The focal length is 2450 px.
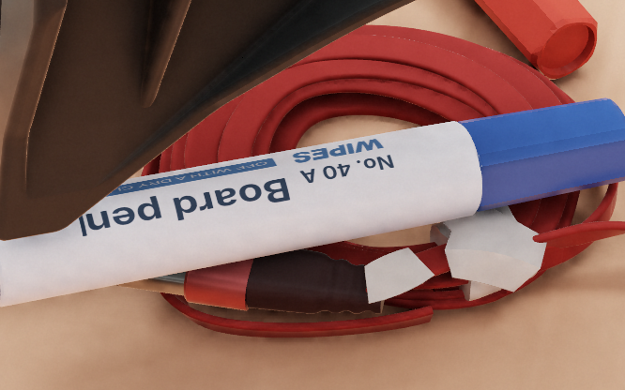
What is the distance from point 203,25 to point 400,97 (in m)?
0.114

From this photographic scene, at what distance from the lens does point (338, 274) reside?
1.466ft

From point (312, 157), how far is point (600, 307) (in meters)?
0.063

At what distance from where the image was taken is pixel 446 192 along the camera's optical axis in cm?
44.9

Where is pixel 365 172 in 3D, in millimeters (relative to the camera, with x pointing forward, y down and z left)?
(444, -4, -10)

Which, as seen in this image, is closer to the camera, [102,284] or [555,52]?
[102,284]

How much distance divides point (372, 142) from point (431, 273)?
2.6 cm

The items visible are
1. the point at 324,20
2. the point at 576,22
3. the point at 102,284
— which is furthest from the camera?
the point at 576,22

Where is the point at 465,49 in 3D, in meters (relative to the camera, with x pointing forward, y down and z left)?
(0.499, -0.030, -0.031)

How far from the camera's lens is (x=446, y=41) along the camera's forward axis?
0.500 meters

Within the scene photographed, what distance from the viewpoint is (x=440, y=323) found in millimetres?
459

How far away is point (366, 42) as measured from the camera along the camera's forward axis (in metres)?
0.499

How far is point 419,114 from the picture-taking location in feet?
1.633

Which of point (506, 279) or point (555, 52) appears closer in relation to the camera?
point (506, 279)

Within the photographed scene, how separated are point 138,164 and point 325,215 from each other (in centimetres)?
4.9

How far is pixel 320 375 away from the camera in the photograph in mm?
450

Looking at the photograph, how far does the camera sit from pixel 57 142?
0.396 meters
